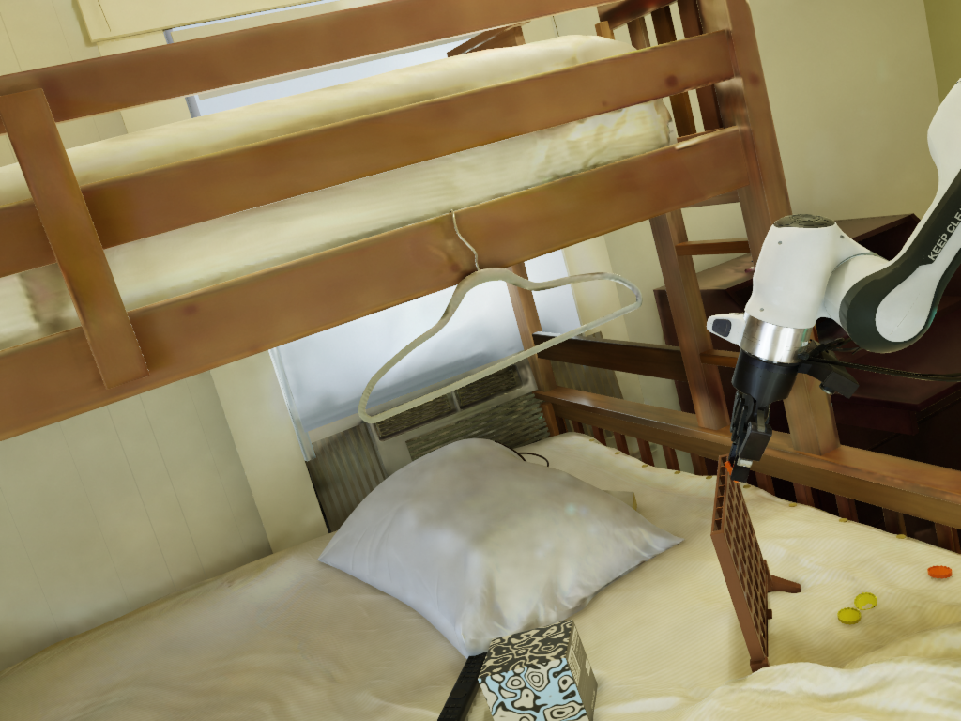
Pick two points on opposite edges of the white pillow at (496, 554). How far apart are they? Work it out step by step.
Physical size ≈ 38.6 cm
Edge pixels: (443, 635), (554, 468)
Size in pixels = sqrt((554 - 443)^2 + (635 - 468)^2) = 201 px
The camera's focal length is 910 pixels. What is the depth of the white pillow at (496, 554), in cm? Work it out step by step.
Distance from the camera = focal length * physical size / size in pixels = 910 * 38.6 / 201 = 174.8 cm
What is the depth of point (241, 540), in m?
2.29
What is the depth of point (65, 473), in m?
2.10
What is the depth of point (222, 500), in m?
2.26
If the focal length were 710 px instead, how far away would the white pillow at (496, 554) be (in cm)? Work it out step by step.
Distance from the camera = focal length * physical size / size in pixels = 710 * 38.6 / 201 = 136.3 cm
